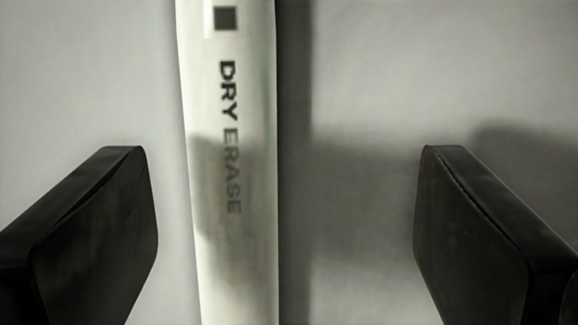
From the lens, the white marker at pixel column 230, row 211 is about 9.1 cm away.
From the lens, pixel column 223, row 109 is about 8.4 cm away.
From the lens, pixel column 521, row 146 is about 10.6 cm away.
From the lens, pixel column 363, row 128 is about 10.4 cm away.
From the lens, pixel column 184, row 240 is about 11.4 cm away.
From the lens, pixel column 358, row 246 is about 11.5 cm away.
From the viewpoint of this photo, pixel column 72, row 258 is 5.1 cm away.
